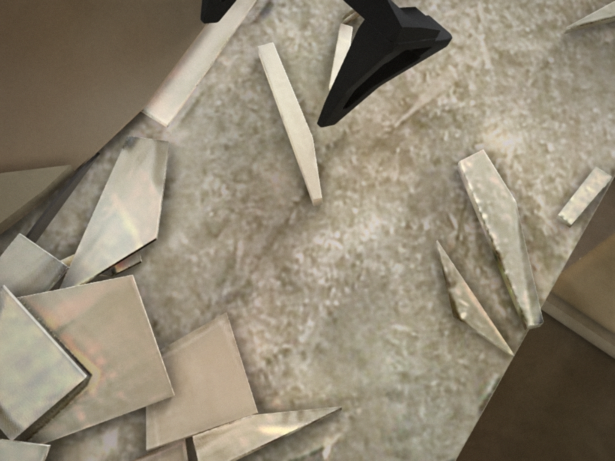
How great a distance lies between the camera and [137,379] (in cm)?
81.2

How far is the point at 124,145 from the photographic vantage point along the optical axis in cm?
86.3

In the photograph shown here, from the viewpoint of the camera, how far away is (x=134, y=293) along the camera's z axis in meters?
0.81

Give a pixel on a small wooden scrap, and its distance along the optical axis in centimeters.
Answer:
(597,179), 85.3 centimeters

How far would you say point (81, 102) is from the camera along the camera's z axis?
34.14 inches

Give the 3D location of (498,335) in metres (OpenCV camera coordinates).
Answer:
(0.123, 0.068, 0.828)

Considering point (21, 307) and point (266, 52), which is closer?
point (21, 307)

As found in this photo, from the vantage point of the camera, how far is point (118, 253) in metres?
0.84

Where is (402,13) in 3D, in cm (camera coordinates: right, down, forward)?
(4.6, -10.6, 62.5)

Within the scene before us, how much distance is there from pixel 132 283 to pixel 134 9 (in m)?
0.20

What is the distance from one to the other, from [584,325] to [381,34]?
1.07 m

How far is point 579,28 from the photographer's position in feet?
2.90

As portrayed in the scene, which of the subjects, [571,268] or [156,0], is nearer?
[156,0]

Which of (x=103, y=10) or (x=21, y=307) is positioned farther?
(x=103, y=10)

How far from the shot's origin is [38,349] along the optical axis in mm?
797

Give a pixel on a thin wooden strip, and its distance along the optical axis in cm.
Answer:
[299,125], 85.4 cm

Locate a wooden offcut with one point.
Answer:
(521, 289)

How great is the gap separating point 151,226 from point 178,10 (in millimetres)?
155

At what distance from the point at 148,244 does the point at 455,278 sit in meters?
0.20

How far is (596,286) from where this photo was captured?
4.896 ft
